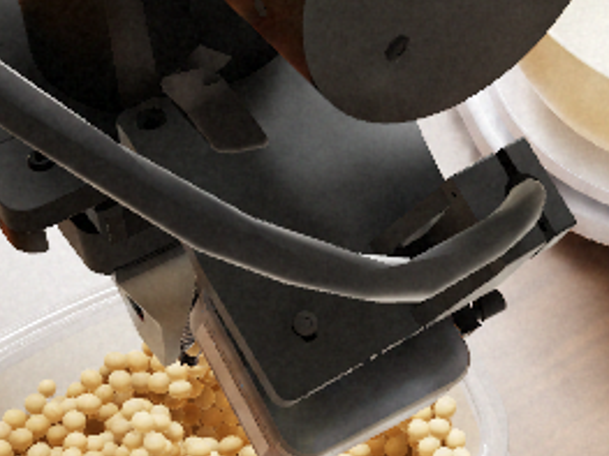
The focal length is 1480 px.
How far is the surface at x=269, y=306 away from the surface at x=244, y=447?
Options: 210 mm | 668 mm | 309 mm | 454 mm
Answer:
210 mm
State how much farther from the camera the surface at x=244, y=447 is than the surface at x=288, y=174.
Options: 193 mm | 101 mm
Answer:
193 mm
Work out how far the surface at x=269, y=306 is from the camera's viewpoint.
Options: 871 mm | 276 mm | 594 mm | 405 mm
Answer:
276 mm
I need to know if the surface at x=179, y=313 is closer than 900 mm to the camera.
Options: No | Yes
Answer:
Yes
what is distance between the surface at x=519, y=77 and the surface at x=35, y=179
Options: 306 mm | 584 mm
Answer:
306 mm
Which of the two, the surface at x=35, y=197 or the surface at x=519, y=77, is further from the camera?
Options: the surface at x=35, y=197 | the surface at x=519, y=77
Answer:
the surface at x=519, y=77
